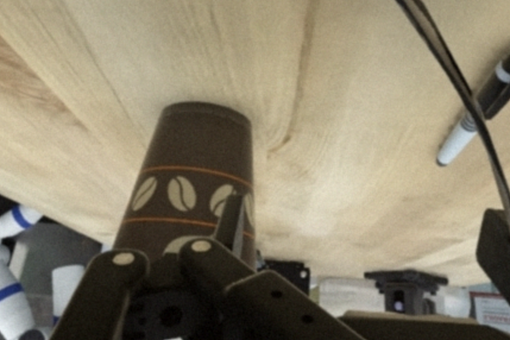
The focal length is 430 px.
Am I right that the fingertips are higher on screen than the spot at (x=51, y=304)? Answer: Yes.
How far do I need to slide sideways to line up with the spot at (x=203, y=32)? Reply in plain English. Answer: For the spot at (x=203, y=32): 6.4 cm left.
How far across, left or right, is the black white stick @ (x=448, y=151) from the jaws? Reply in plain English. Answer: 7.3 cm right, roughly.
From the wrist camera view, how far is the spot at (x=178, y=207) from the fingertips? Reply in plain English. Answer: Something like 9.2 cm.
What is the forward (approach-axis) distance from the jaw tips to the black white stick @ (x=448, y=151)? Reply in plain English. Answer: Around 9.8 cm forward.
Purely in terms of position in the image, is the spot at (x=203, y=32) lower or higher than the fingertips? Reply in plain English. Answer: The spot at (x=203, y=32) is higher in the image.
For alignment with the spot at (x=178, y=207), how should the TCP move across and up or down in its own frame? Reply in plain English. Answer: Go 8.1 cm left and 2.0 cm down.
